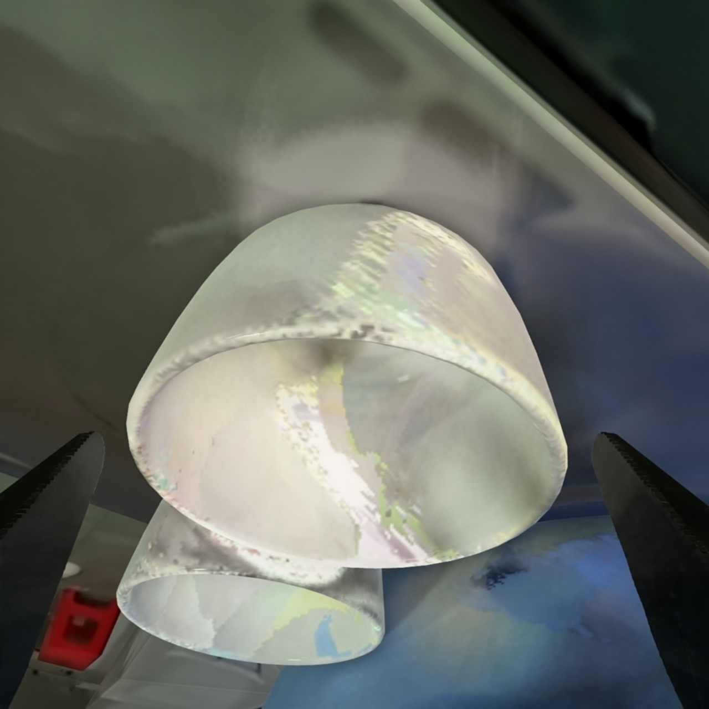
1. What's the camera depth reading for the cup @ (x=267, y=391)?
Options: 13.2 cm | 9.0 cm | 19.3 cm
13.2 cm
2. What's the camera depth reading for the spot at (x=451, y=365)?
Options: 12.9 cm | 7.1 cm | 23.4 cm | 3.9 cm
12.9 cm
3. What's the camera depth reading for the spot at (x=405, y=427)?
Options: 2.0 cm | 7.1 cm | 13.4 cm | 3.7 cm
13.4 cm
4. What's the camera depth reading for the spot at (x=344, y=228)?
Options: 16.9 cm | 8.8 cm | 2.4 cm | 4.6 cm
8.8 cm
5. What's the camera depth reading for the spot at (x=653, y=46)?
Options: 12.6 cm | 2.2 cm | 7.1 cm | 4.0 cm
12.6 cm
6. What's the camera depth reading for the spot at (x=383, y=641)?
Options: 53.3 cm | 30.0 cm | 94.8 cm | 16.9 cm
16.9 cm
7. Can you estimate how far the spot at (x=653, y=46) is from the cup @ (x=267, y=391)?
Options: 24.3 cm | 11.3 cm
11.3 cm
